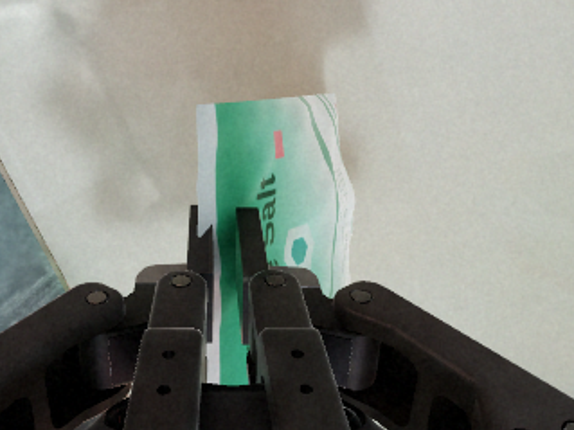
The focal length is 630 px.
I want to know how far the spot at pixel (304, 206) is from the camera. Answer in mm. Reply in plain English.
By my estimate, the spot at pixel (304, 206) is 231 mm from the camera.
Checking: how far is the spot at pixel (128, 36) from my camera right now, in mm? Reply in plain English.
The camera sees the spot at pixel (128, 36) at a depth of 316 mm.
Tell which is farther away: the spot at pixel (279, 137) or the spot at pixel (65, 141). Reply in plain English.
Depth comparison of the spot at pixel (279, 137) and the spot at pixel (65, 141): the farther is the spot at pixel (65, 141).
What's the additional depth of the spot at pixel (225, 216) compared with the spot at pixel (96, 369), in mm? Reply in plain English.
The distance from the camera to the spot at pixel (225, 216) exceeds that to the spot at pixel (96, 369) by 42 mm.
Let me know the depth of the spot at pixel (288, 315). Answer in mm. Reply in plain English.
Along the camera's viewing axis, the spot at pixel (288, 315) is 134 mm out.
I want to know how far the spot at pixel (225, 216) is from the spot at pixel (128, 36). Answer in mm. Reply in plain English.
Measured point to point, the spot at pixel (225, 216) and the spot at pixel (128, 36) are 178 mm apart.
